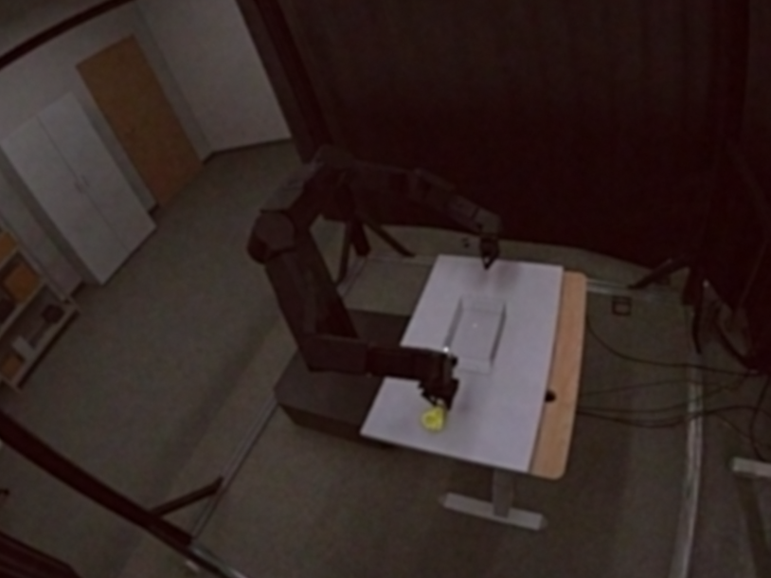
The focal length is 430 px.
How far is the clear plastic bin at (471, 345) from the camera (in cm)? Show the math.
True size ≈ 16.6 cm
Opposite edges: (449, 326), (500, 340)
Size in pixels = √((500 − 449)² + (340 − 326)²) = 53 px
Depth = focal length × true size / size in pixels = 430 × 16.6 / 53 = 134.7 cm
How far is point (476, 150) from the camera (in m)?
2.127
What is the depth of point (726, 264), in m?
1.537
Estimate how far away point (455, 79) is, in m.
1.864
